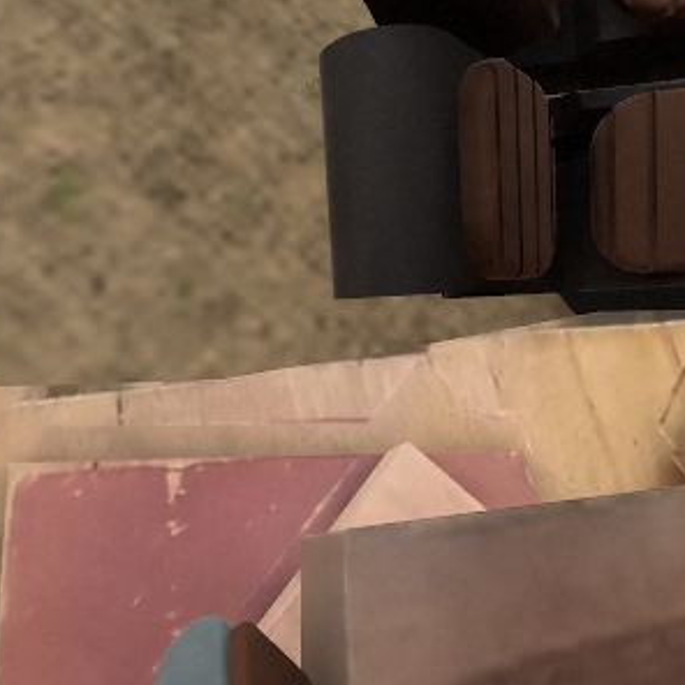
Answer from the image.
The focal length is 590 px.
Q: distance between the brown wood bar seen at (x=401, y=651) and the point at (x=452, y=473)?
approx. 13.9 centimetres
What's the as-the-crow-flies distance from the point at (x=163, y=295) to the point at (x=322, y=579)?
approx. 98.0 centimetres
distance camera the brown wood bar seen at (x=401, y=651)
approx. 7.8 centimetres
